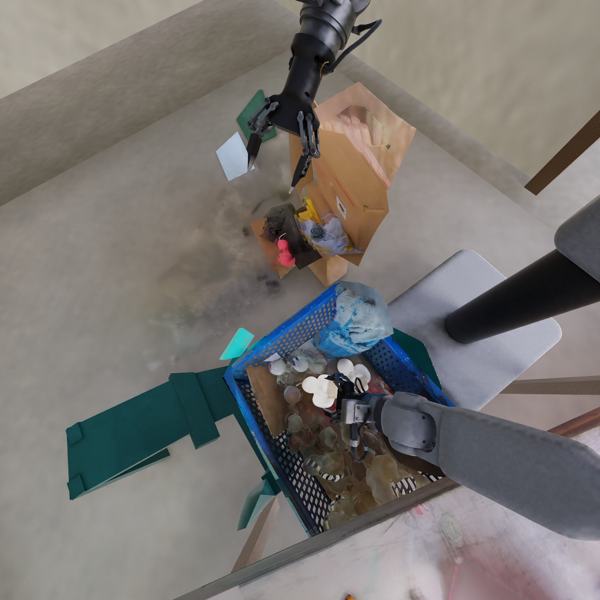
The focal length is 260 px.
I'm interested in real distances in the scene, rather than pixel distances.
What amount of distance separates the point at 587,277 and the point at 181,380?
39.62 inches

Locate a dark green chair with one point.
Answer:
(92, 451)

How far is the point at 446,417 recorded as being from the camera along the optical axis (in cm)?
39.1

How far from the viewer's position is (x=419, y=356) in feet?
2.661

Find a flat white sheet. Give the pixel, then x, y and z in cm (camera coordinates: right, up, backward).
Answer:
(228, 158), at (-47.0, 93.9, -170.9)

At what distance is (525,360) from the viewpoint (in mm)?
920

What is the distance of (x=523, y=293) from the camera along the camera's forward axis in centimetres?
60.1

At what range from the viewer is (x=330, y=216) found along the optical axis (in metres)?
1.002

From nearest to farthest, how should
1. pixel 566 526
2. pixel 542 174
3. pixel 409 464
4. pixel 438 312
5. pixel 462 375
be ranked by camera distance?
1. pixel 566 526
2. pixel 409 464
3. pixel 462 375
4. pixel 438 312
5. pixel 542 174

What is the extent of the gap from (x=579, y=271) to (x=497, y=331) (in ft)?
1.092

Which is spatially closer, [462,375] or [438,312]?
[462,375]

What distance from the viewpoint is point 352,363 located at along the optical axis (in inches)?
31.58

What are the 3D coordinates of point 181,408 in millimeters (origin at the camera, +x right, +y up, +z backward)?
(-365, -333, -795)

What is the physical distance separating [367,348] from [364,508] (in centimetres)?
36.2

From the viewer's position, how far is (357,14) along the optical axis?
39.9 cm

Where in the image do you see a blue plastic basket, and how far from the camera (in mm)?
(262,390), 678 mm

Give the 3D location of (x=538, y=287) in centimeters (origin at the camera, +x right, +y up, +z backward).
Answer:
(51.9, 2.7, -56.1)

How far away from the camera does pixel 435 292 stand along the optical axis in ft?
3.384

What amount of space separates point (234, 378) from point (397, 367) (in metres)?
0.429

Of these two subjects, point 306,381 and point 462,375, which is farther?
point 462,375
